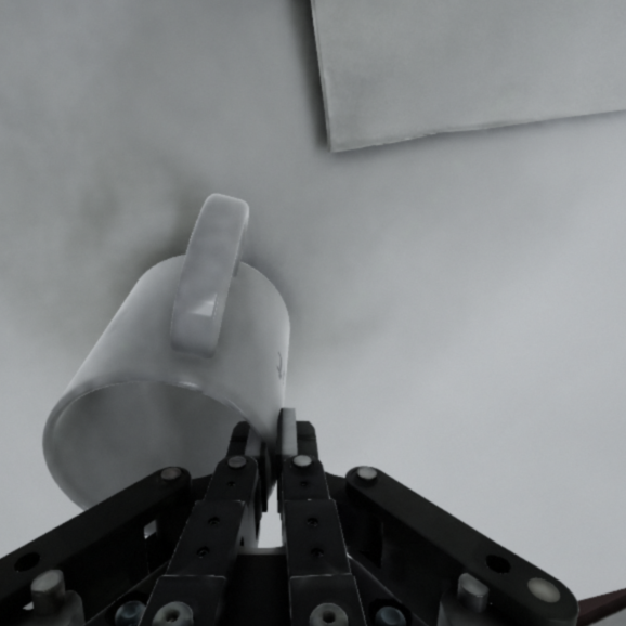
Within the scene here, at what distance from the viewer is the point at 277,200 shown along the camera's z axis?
211 millimetres

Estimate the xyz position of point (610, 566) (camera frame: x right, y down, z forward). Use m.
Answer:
(0.253, 0.217, 0.375)

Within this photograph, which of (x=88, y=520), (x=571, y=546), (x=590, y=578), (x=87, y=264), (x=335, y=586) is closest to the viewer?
(x=335, y=586)

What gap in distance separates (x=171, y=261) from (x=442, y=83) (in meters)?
0.136

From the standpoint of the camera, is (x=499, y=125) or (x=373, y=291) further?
(x=373, y=291)

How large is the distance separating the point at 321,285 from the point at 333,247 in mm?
22

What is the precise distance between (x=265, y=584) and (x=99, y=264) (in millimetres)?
193

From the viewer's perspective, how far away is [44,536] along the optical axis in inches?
3.74

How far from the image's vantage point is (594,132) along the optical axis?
0.198 m

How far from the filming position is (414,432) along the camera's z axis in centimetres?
29.2

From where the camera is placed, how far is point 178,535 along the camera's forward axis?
0.116 meters

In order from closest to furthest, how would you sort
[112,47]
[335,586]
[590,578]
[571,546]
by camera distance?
[335,586], [112,47], [571,546], [590,578]

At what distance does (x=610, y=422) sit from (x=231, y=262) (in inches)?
10.96

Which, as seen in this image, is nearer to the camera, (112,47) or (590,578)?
(112,47)

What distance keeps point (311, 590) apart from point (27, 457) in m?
0.317

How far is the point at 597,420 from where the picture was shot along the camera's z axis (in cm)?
28.6

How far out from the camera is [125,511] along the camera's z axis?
0.104 m

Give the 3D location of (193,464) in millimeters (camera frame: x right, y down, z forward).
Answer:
(-55, 70, 194)

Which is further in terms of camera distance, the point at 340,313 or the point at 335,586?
the point at 340,313

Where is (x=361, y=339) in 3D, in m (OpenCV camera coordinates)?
(0.027, 0.016, 0.253)

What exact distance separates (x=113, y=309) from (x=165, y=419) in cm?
7.5

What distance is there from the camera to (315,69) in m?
0.184

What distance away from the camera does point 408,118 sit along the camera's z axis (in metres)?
0.188
